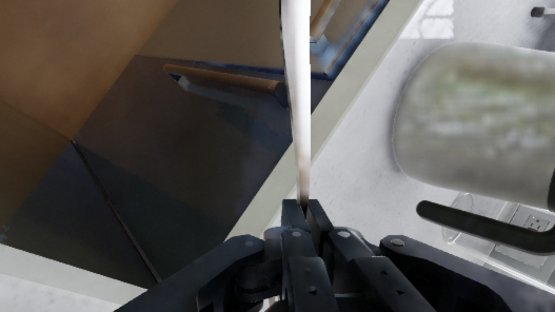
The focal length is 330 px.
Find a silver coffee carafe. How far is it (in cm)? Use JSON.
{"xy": [537, 112], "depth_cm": 25.3}
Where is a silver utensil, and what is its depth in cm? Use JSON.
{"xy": [298, 11], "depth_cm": 13.4}
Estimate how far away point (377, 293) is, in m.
0.086
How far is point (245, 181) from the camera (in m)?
0.356
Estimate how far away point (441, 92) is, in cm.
30.0
